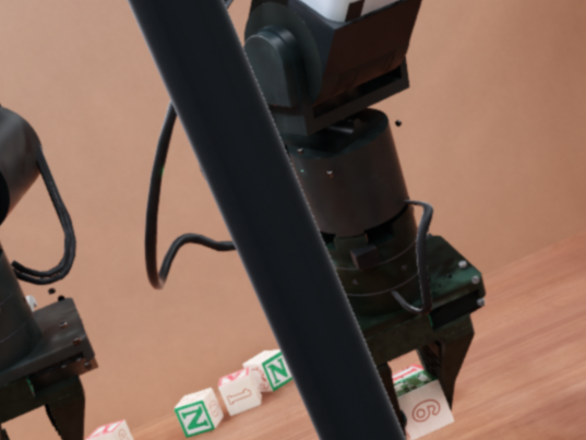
1. Straight-line distance, the white cube near (x=432, y=403) to point (x=7, y=40)? Answer in centimetres. No need to be exact.
59cm
2. Which is nearer to us in this shot, the white cube near (x=432, y=403) or point (x=268, y=361)?
the white cube near (x=432, y=403)
3. Tell me the distance from the viewpoint to point (x=7, y=40). Answer in centimetres. No need to be exact.
114cm
4. How long would a straight line from point (x=268, y=361) to point (x=350, y=249) be? Answer in centimetres. No need to be exact.
46cm
5. As seen in the photo, which lies farther from the camera: point (x=350, y=249) or point (x=176, y=375)?
point (x=176, y=375)
6. Please determine how far apart point (x=176, y=375) and point (x=109, y=26) are. Answer in centimetres. No need to be exact.
34cm
